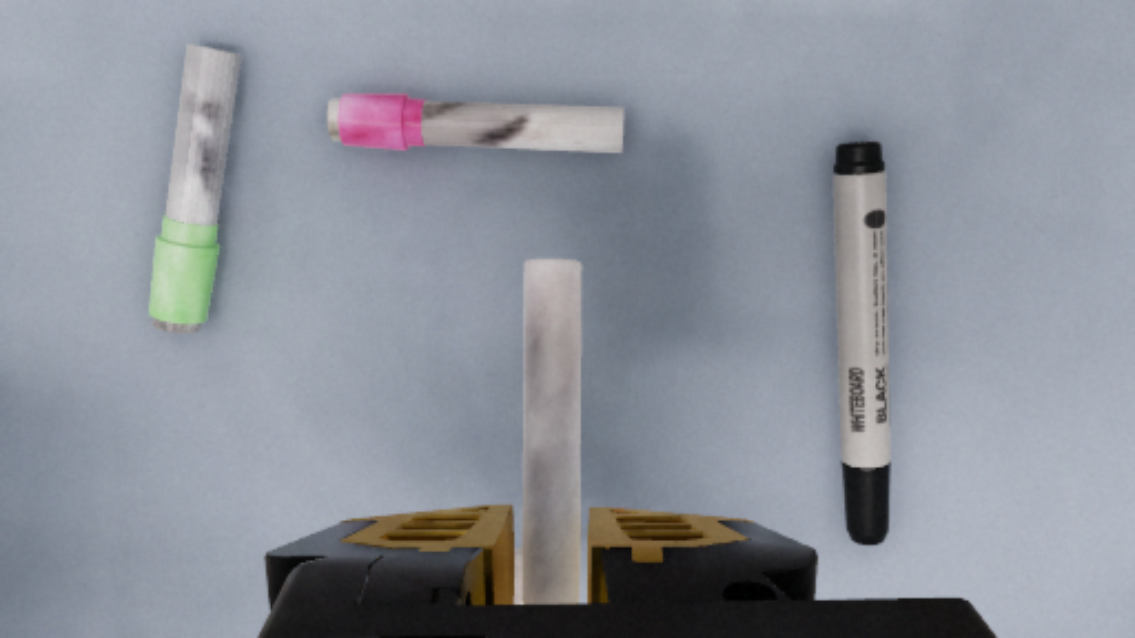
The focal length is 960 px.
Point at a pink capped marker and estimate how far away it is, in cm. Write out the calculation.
Position in the image: (577, 134)
Edge pixels: (421, 123), (622, 130)
Size in pixels = sqrt((622 - 421)**2 + (130 - 123)**2) = 201 px
Actual size ~ 6.6 cm
Distance from the camera = focal length * actual size / size in pixels = 960 * 6.6 / 201 = 31.5 cm
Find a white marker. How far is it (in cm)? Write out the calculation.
Position in the image: (870, 441)
Edge pixels: (858, 141), (865, 466)
Size in pixels = sqrt((865 - 858)**2 + (466 - 141)**2) = 325 px
Actual size ~ 11.0 cm
Distance from the camera = focal length * actual size / size in pixels = 960 * 11.0 / 325 = 32.5 cm
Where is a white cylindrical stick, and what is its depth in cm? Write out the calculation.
Position in the image: (544, 422)
Edge pixels: (523, 431), (580, 431)
Size in pixels = 580 - 523 = 57 px
Actual size ~ 1.0 cm
Distance from the camera = focal length * actual size / size in pixels = 960 * 1.0 / 57 = 16.8 cm
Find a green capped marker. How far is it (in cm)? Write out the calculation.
Position in the image: (187, 198)
Edge pixels: (189, 223), (214, 48)
Size in pixels = sqrt((214 - 189)**2 + (223 - 48)**2) = 177 px
Actual size ~ 5.8 cm
Distance from the camera = focal length * actual size / size in pixels = 960 * 5.8 / 177 = 31.5 cm
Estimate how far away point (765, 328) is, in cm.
33.6
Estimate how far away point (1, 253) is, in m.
0.340
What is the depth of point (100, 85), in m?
0.327
